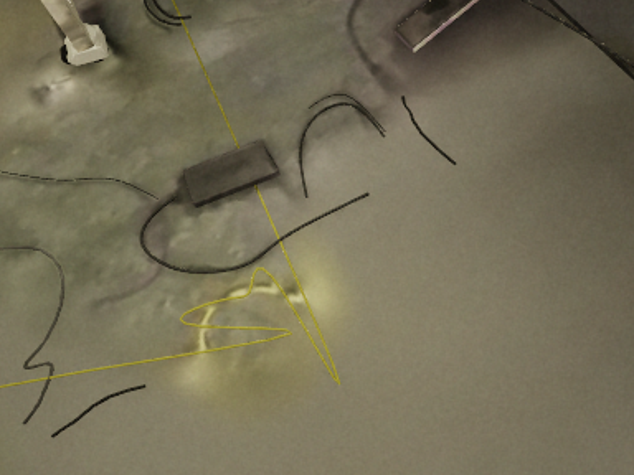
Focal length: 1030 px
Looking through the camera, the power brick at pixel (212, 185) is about 2.14 m away.
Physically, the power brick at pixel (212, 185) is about 0.18 m in length.
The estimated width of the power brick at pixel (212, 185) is 0.09 m.
